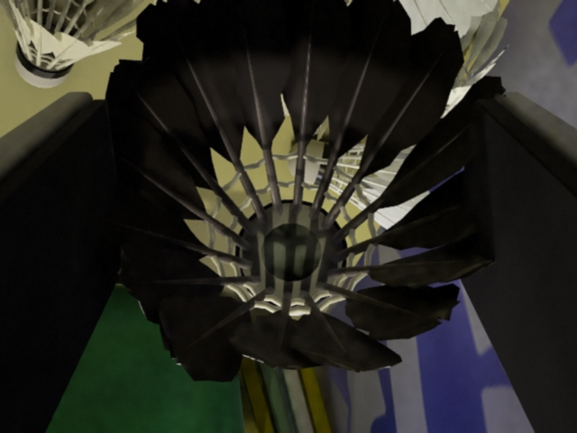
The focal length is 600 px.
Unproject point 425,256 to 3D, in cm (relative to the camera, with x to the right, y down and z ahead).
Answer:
(2.4, 0.7, 10.5)

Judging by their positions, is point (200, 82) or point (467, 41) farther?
point (467, 41)

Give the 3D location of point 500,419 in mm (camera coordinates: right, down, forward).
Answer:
(100, 96, 287)

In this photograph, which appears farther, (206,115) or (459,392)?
(459,392)

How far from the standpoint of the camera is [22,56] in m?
0.272

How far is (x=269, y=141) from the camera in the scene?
0.410 ft

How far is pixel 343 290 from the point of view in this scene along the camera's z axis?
12.1 centimetres

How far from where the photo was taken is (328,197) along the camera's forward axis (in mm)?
136

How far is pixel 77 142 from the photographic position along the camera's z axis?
0.077 meters

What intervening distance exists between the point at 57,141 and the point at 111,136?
20 millimetres

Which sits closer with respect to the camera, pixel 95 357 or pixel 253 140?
pixel 253 140

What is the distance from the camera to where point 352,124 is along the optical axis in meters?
0.118

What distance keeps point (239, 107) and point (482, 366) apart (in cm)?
23.9

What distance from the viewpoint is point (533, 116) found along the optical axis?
3.11 inches

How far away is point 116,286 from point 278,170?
0.175 metres

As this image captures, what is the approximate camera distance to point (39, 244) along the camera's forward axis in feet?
0.215

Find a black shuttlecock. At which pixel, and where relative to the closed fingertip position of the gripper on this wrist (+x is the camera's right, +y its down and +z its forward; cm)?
[349, 48], offset (1.0, -2.4, 0.7)

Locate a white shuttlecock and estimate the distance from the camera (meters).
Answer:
(47, 62), 0.267 meters

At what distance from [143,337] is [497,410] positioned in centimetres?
26.3
